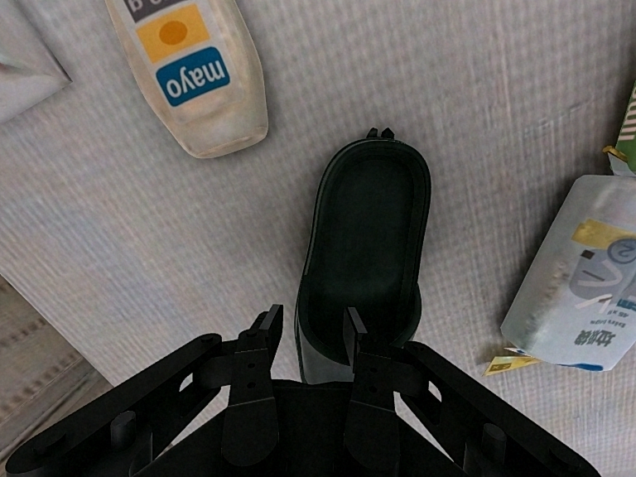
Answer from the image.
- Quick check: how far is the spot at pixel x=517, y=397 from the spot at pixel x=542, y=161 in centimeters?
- 29.5 centimetres
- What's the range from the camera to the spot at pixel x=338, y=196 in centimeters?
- 17.5 centimetres
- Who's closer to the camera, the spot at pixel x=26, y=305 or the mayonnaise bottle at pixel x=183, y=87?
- The mayonnaise bottle at pixel x=183, y=87
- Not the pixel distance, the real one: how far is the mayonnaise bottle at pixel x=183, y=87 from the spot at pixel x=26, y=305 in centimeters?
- 42.5 centimetres
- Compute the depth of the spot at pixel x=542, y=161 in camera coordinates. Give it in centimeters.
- 18.5 centimetres
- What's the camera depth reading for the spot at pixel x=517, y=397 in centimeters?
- 27.9 centimetres
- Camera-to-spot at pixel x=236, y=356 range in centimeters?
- 7.8 centimetres
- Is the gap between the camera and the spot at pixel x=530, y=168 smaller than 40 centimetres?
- Yes
